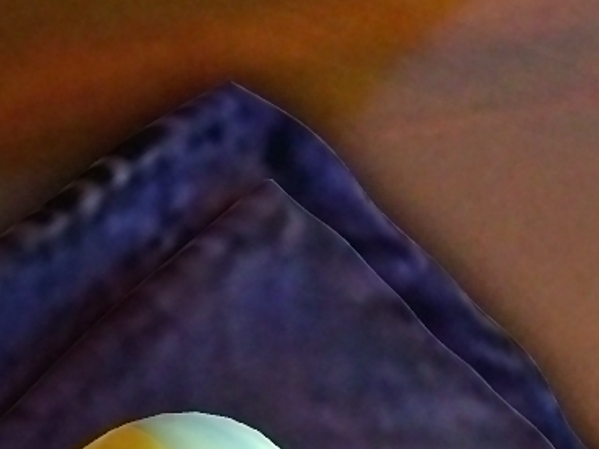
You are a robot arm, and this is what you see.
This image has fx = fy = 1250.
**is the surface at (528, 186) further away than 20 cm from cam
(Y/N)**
N

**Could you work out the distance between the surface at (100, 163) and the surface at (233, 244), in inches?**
0.5 in

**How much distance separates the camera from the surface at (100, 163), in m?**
0.107 m

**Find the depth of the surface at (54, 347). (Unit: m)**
0.105 m

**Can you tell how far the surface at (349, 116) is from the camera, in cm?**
11.8 cm

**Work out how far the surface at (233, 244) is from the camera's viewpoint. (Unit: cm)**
10.4 cm

